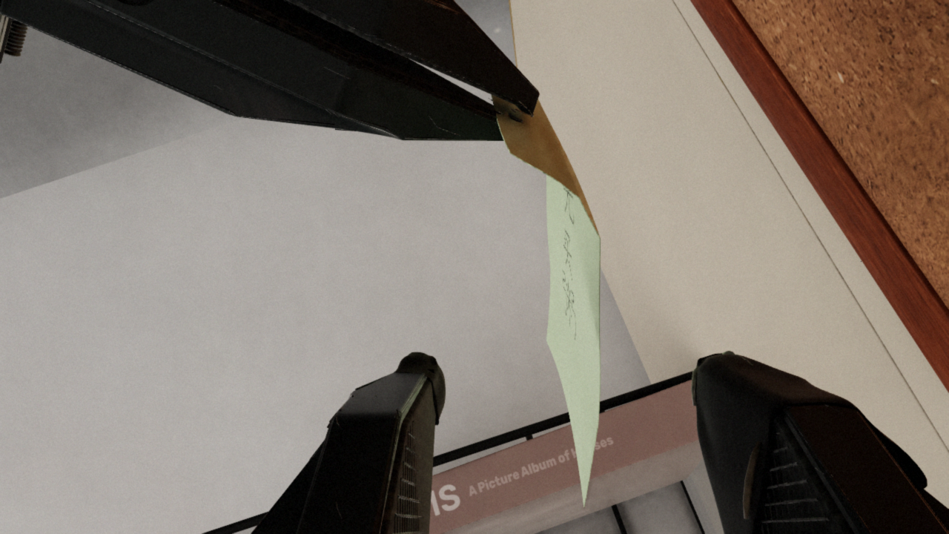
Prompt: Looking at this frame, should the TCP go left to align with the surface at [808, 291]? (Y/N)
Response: N

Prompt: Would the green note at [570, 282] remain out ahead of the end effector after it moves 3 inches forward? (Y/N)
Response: N

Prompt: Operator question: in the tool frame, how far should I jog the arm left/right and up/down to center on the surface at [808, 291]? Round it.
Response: right: 5 inches, down: 3 inches

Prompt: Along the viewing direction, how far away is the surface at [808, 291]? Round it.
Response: 11 inches

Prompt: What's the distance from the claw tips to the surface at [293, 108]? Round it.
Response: 2 inches

